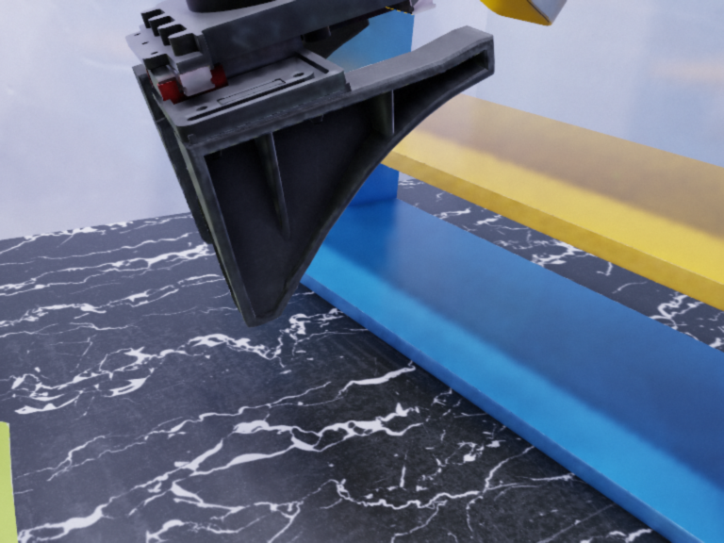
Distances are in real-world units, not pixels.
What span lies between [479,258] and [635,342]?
169 mm

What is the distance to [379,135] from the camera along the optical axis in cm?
23.2

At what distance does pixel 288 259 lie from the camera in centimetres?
24.8

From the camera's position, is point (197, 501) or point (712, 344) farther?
point (712, 344)

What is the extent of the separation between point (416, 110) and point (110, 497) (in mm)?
265

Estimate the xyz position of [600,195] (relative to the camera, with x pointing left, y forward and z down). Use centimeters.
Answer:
(-14.2, 42.4, -4.5)

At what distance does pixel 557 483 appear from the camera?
15.96 inches

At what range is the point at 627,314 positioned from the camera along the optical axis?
0.577m

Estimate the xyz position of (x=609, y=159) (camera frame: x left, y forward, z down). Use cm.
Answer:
(-17.3, 50.0, -7.8)

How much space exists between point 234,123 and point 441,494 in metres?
0.264

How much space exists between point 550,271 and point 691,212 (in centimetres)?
23.8

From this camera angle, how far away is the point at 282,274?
0.819ft

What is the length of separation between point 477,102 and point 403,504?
39.8 centimetres

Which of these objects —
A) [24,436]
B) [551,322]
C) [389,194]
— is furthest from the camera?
[389,194]

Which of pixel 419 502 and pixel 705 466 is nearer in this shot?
pixel 419 502

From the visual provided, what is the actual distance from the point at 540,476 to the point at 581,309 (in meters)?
0.204

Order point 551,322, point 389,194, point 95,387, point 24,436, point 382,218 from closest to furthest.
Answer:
point 24,436
point 95,387
point 551,322
point 382,218
point 389,194

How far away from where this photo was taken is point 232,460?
40.2 centimetres

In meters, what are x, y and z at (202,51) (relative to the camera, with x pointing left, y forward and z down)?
(0.046, 0.206, -0.063)

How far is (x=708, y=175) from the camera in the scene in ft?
1.579

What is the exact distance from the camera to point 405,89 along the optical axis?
0.234 meters

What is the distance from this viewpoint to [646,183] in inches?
17.88

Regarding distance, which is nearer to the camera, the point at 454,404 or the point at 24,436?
the point at 24,436
